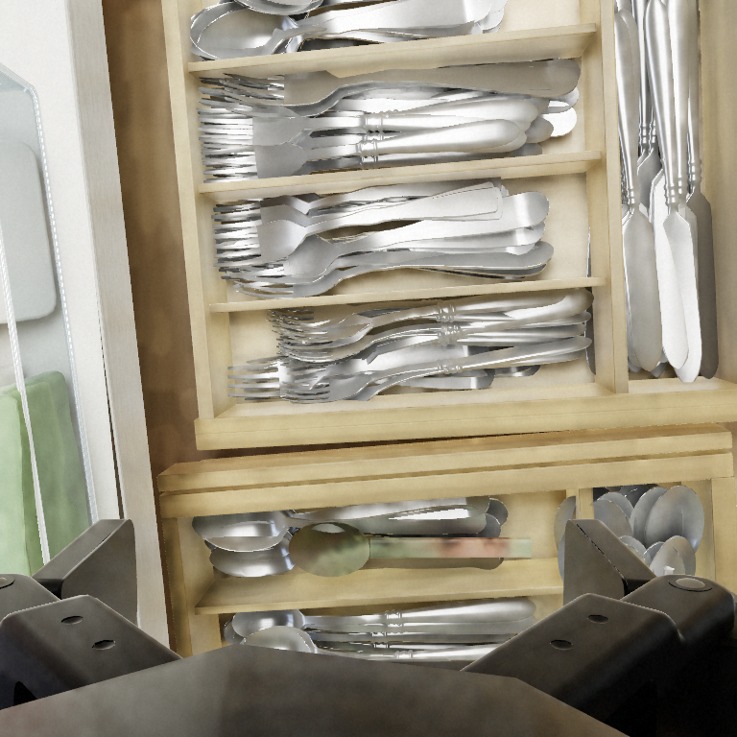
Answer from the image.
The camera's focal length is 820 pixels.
Prompt: Tell me the distance between the camera and the fork @ (504, 231). Use a full sentence.
Response: Along the camera's viewing axis, the fork @ (504, 231) is 48.7 cm out.

Prompt: Say the depth of the table knives @ (672, 35). Use a full sentence.
Response: The table knives @ (672, 35) sit 45.2 cm from the camera.

Prompt: Report the point-to-point distance between pixel (535, 576) and pixel (630, 500). Use a full sentence.
Response: A straight line from pixel (535, 576) to pixel (630, 500) would be 7.3 cm long.

Prompt: is pixel (563, 284) behind pixel (732, 681) depth-wise
Response: yes

